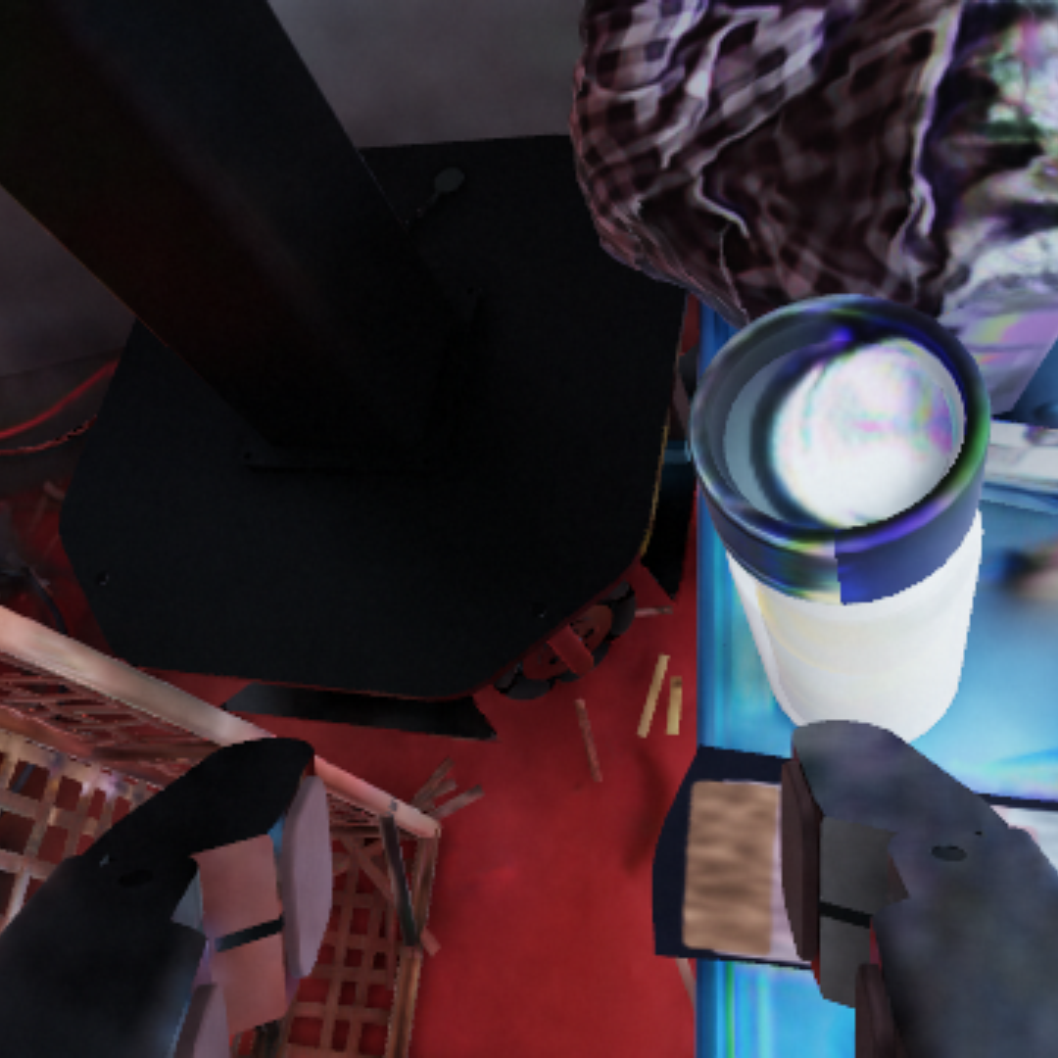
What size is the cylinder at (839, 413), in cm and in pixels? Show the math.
Actual size ≈ 8.4 cm
Edges: (839, 293), (839, 604)
Size in pixels = 604 - 293 = 311 px
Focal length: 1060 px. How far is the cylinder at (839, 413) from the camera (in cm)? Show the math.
Distance from the camera = focal length × actual size / size in pixels = 1060 × 8.4 / 311 = 28.6 cm
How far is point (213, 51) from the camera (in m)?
0.567
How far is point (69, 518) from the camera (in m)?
0.899
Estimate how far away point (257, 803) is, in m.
0.185
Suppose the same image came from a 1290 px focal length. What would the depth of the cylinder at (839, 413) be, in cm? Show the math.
Distance from the camera = focal length × actual size / size in pixels = 1290 × 8.4 / 311 = 34.8 cm
